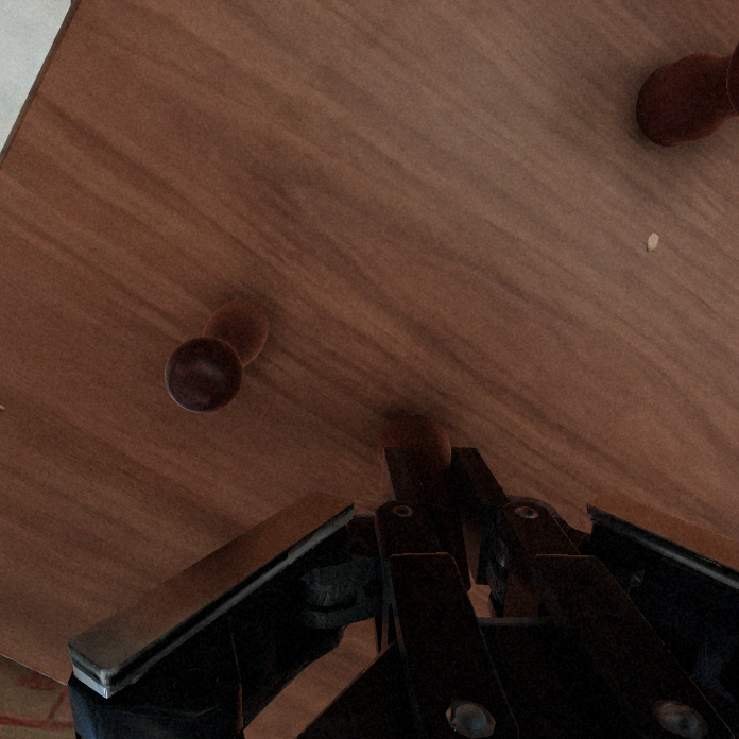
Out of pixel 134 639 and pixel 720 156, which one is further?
pixel 720 156

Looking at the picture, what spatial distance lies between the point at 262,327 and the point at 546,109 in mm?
111

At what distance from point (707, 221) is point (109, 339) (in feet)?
0.665

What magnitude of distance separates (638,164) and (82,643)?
7.78 inches

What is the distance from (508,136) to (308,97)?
0.063 metres

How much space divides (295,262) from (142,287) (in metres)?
0.051

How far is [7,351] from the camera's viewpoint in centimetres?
18.7

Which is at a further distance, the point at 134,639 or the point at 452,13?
the point at 452,13

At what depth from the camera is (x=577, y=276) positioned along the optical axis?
197 millimetres

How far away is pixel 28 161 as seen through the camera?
0.567 ft

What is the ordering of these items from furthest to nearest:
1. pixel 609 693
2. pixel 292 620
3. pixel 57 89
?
pixel 57 89 > pixel 292 620 > pixel 609 693

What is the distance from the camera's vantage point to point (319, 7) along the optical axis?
0.169m

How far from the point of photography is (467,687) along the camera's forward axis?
73 mm

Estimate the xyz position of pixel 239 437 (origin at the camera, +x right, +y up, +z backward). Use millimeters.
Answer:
(-47, -25, -202)

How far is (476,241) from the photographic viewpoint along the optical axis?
0.626ft

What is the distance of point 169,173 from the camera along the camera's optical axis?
0.582 feet

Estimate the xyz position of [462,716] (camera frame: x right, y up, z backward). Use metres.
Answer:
(0.011, -0.041, -0.067)

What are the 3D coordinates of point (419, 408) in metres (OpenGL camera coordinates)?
(0.017, -0.014, -0.204)

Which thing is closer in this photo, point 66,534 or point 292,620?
point 292,620

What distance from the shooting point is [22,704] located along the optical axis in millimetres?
223

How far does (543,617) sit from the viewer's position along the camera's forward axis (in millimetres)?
98

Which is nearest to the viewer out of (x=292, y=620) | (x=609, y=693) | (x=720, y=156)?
(x=609, y=693)

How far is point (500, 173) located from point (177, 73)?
10.4 centimetres
